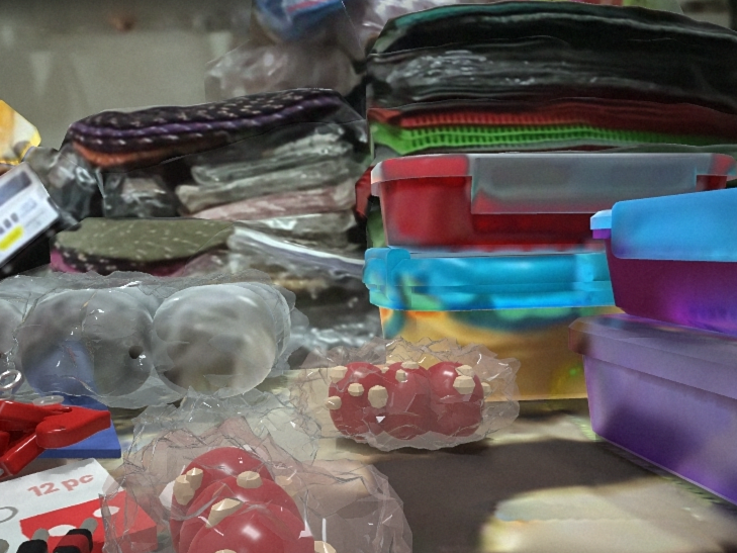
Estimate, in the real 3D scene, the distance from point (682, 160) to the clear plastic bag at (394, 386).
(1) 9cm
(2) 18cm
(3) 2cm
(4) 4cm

(2)

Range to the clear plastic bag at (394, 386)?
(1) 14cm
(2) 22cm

(2)

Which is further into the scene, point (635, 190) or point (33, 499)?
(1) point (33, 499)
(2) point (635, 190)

(2)

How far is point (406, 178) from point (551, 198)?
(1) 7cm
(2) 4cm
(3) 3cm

(1)

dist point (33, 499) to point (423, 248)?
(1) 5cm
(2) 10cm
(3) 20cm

(3)

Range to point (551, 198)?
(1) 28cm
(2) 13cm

(1)

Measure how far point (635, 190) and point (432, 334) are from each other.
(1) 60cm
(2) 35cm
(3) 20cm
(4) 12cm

(4)

